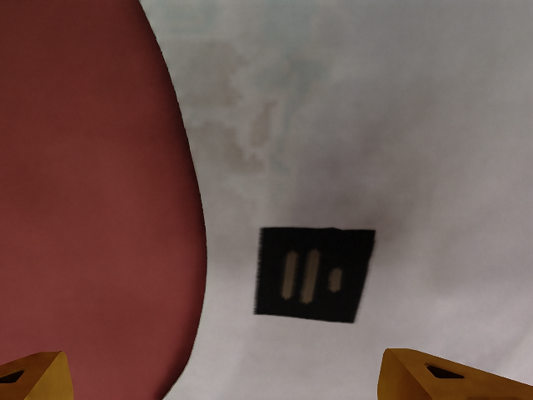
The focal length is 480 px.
finger alignment to pixel (250, 217): right: 0.2 in, up: 0.9 in
pixel (448, 336) side relative to gripper (left/right): right
L/R of pixel (531, 337) w.r.t. gripper: right
approach-axis distance from the fingertips to pixel (448, 336): 0.9 in
